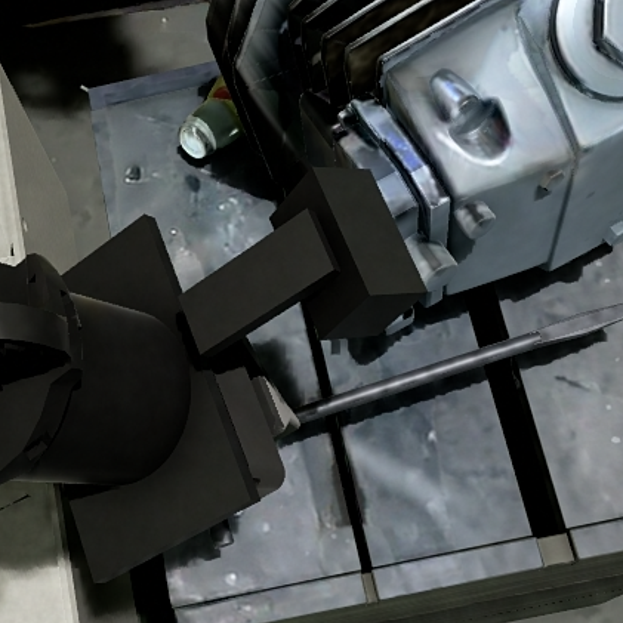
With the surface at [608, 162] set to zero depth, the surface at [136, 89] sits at 15.1 cm.
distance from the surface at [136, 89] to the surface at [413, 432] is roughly 23.1 cm
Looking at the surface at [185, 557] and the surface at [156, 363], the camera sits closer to the surface at [156, 363].
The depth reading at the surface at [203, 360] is 31.1 cm.
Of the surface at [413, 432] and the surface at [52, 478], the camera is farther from the surface at [413, 432].
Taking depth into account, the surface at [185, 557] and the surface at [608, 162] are 23.7 cm apart.
